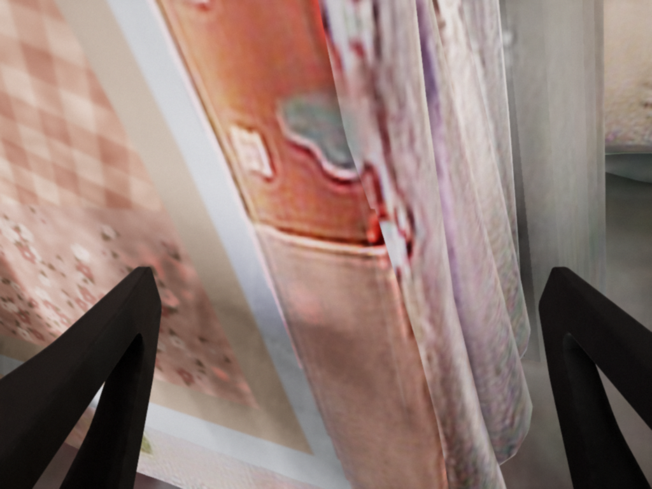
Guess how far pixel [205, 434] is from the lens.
207 millimeters
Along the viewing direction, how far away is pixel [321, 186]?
110 millimeters
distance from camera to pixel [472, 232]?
134 millimeters
